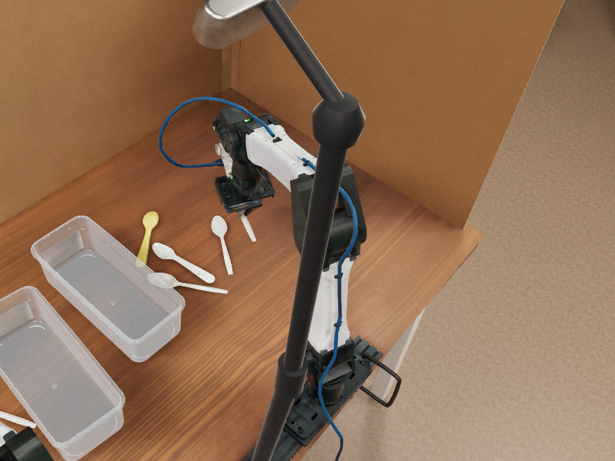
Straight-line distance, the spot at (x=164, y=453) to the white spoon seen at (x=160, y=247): 0.5 metres.
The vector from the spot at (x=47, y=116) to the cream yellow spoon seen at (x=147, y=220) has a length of 0.3 metres.
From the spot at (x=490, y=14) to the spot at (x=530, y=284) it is 1.4 metres.
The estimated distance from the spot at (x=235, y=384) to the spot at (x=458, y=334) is 1.2 metres.
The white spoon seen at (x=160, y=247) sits 1.4 metres from the camera.
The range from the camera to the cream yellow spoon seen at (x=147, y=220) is 1.5 metres.
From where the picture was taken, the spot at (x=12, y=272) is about 1.3 metres away.
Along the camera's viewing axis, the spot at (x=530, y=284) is 2.4 metres out.
